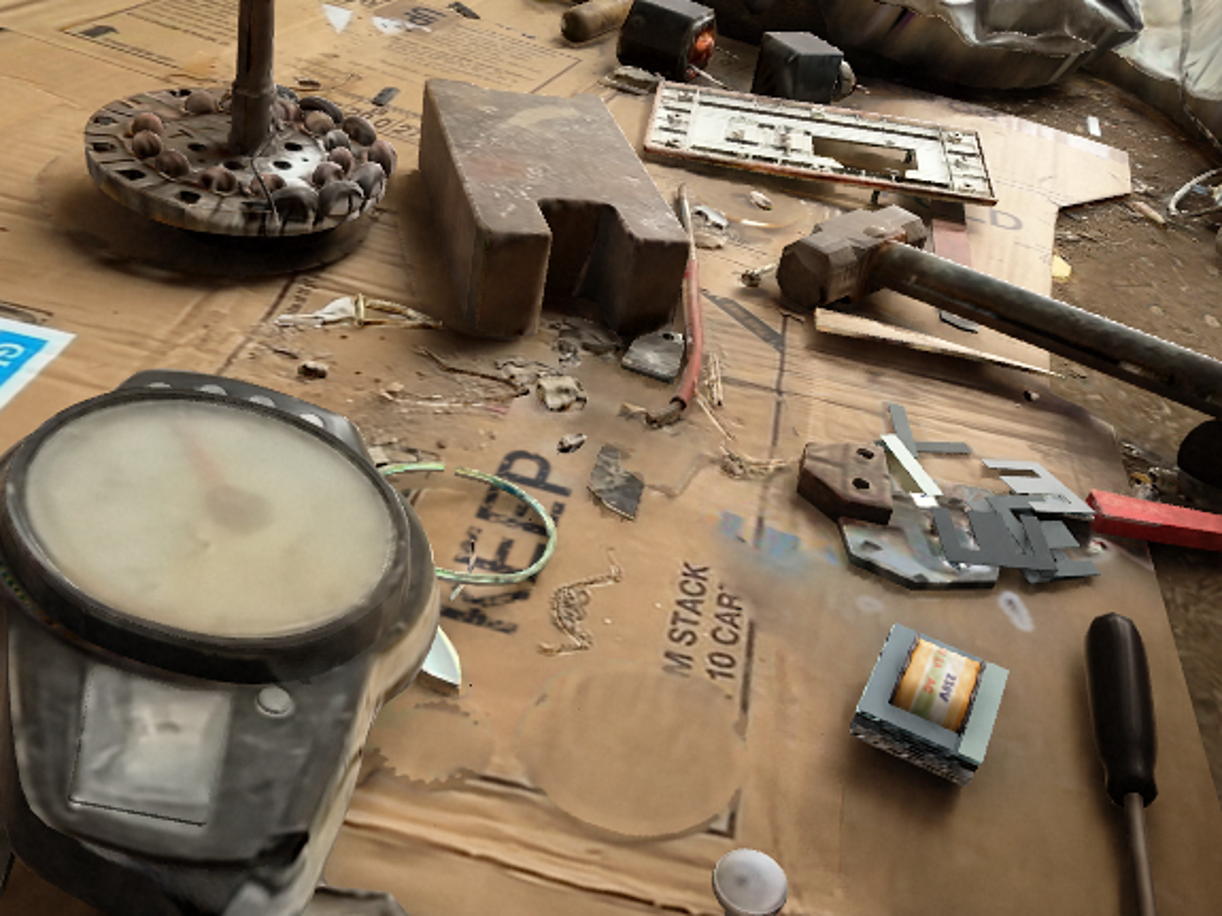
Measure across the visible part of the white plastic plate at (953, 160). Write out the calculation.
Actual size ≈ 24.4 cm
Edges: (648, 122), (992, 175)
Size in pixels = sqrt((992 - 648)^2 + (175 - 122)^2) = 348 px
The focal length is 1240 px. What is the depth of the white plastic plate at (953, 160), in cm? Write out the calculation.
Distance from the camera = focal length * actual size / size in pixels = 1240 * 24.4 / 348 = 86.9 cm
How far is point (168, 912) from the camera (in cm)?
27.3
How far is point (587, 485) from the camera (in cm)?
51.1
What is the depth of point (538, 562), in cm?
46.2
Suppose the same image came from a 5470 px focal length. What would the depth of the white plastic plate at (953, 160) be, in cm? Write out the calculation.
Distance from the camera = focal length * actual size / size in pixels = 5470 * 24.4 / 348 = 383.5 cm
